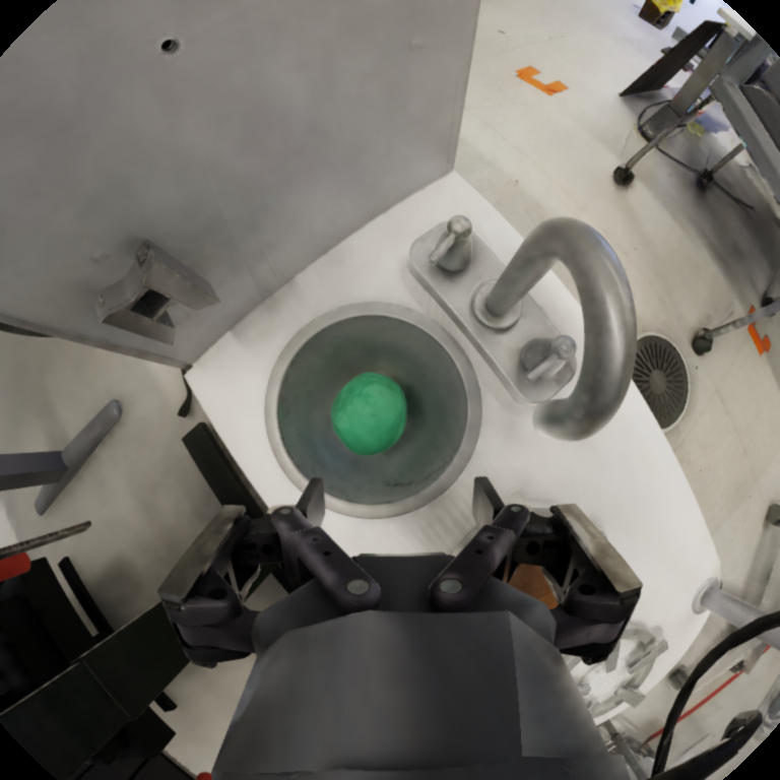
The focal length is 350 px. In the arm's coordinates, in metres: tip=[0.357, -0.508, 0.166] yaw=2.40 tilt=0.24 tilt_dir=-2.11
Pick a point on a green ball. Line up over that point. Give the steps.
Green ball: at (375, 409)
Spot straight below the gripper: (403, 461)
Error right in the image ≈ -0.019 m
Error up in the image ≈ 0.045 m
Image right, in the arm's axes = (cos(yaw), sin(yaw)) = (cos(2.40), sin(2.40)) = (-0.737, 0.675)
Image up, in the arm's axes = (-sin(yaw), cos(yaw)) = (-0.675, -0.737)
Move = error right * image right + error up * image up = -0.019 * (-0.737, 0.675) + 0.045 * (-0.675, -0.737) = (-0.016, -0.046) m
Target = tip + move = (0.357, -0.508) + (-0.016, -0.046) = (0.341, -0.554) m
Distance to move = sqrt((-0.016)^2 + (-0.046)^2) = 0.049 m
Lined up to begin with (within 0.02 m)? 0.049 >= 0.02, so no
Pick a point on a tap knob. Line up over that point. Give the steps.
Tap knob: at (548, 356)
Spot straight below the gripper: (403, 461)
Error right in the image ≈ 0.089 m
Error up in the image ≈ 0.073 m
Image right, in the arm's axes = (cos(yaw), sin(yaw)) = (cos(2.40), sin(2.40)) = (-0.737, 0.675)
Image up, in the arm's axes = (-sin(yaw), cos(yaw)) = (-0.675, -0.737)
Move = error right * image right + error up * image up = 0.089 * (-0.737, 0.675) + 0.073 * (-0.675, -0.737) = (-0.115, 0.006) m
Target = tip + move = (0.357, -0.508) + (-0.115, 0.006) = (0.242, -0.502) m
Distance to move = sqrt((-0.115)^2 + 0.006^2) = 0.115 m
Lined up to begin with (within 0.02 m)? 0.115 >= 0.02, so no
